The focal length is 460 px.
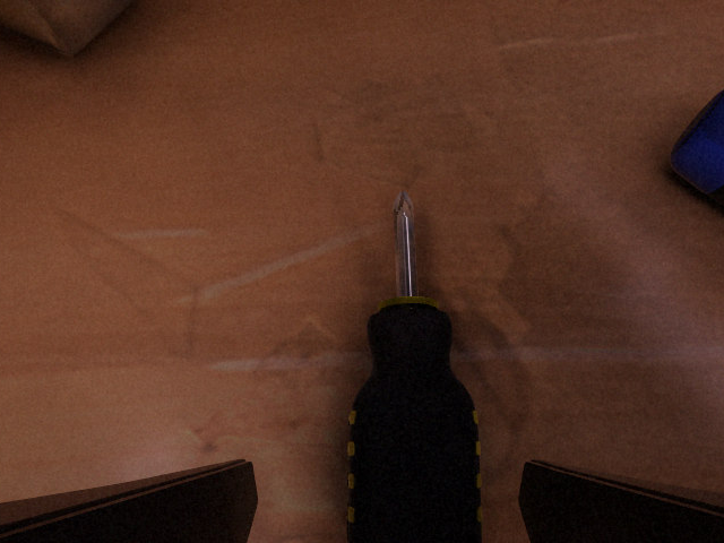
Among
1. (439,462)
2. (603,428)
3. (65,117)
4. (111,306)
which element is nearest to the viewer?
(439,462)

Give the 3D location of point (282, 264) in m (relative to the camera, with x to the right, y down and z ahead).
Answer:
(-0.026, -0.002, 0.152)

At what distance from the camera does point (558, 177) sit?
0.16 m

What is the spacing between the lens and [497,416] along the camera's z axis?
130 millimetres

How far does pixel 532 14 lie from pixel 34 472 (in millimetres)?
234

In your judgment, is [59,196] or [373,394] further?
[59,196]

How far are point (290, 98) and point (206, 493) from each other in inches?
5.76

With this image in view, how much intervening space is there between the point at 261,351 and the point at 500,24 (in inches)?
6.22

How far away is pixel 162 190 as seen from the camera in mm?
165

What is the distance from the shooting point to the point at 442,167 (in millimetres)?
162

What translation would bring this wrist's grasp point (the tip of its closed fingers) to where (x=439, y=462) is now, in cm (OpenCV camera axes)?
(1.1, -0.1, 0.5)

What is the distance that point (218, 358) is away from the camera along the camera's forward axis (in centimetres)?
14.1

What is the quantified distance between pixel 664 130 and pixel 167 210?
178 millimetres

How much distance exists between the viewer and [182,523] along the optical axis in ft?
0.20

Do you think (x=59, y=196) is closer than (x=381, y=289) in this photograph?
No

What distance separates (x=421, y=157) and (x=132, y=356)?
0.374 feet

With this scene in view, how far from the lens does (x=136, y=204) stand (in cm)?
16.4

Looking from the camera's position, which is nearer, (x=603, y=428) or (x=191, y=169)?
(x=603, y=428)

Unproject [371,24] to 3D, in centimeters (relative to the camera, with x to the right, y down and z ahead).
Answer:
(0.4, -10.1, 19.0)

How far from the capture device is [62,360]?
0.473 feet

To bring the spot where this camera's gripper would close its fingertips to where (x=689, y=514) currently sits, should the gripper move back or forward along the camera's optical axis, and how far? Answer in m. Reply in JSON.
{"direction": "back", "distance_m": 0.050}

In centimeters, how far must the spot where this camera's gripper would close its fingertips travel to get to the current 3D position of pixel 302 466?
4.3

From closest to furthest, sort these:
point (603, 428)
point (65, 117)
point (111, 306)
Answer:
point (603, 428), point (111, 306), point (65, 117)

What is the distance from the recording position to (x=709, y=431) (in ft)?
0.41

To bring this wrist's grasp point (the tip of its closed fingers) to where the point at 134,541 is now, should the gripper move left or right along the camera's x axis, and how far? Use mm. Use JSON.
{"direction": "left", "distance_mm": 30}

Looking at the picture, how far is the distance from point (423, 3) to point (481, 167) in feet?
0.27

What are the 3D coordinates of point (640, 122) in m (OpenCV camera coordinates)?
(0.101, -0.054, 0.164)
